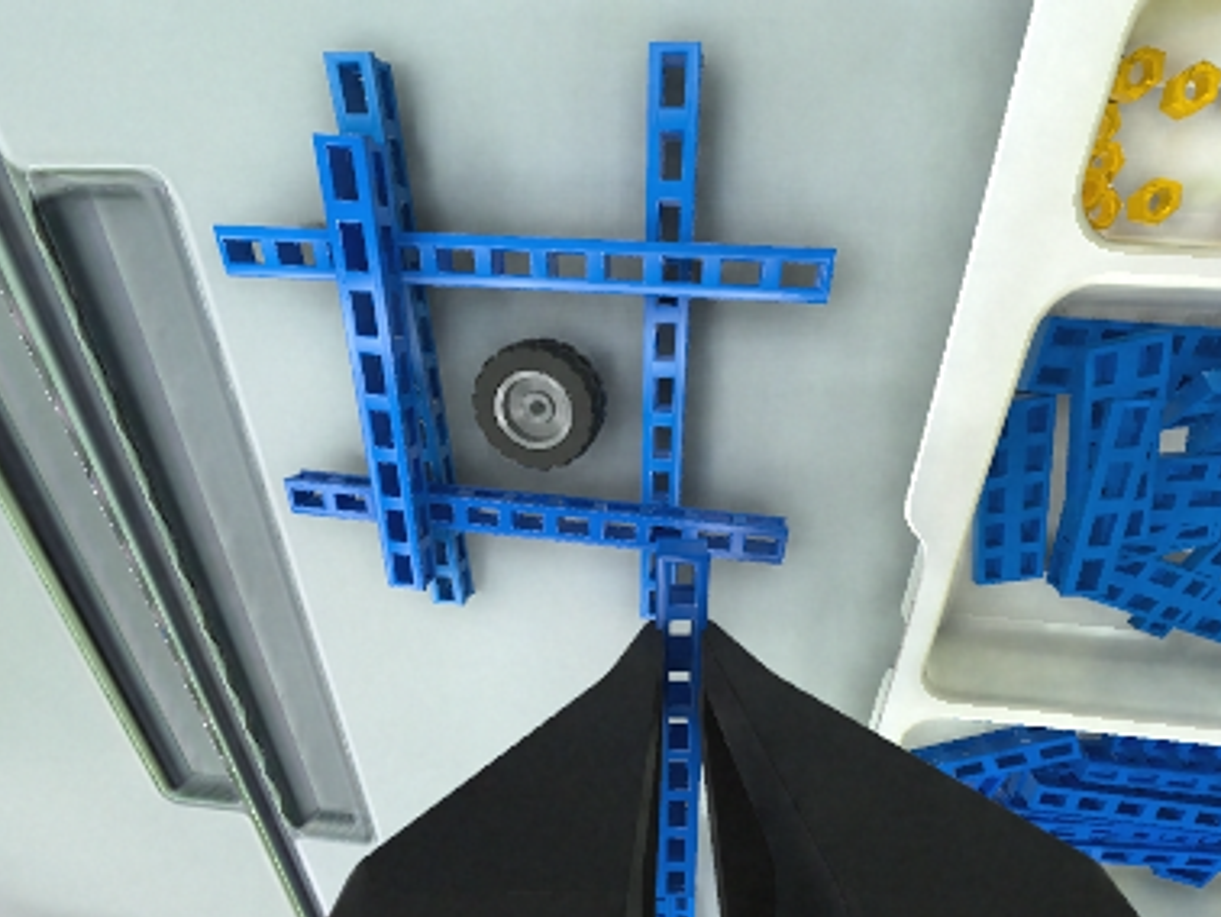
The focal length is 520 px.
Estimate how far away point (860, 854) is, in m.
0.036
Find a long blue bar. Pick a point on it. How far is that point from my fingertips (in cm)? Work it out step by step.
Where the fingertips would meet: at (680, 649), depth ≈ 11.0 cm
Long blue bar: at (389, 376), depth ≈ 11.0 cm
Ahead = object depth - fingertip depth = 11.0 - 11.0 = 0.0 cm
Right of the fingertips ≈ -6.1 cm
Down from the fingertips ≈ -5.7 cm
Total distance = √(ahead² + right² + down²) = √(0.0² + (-6.1)² + (-5.7)²) = 8.3 cm
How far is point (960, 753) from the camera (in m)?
0.159
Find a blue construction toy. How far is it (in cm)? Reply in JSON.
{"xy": [1154, 586], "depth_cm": 13.0}
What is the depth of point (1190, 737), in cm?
12.2
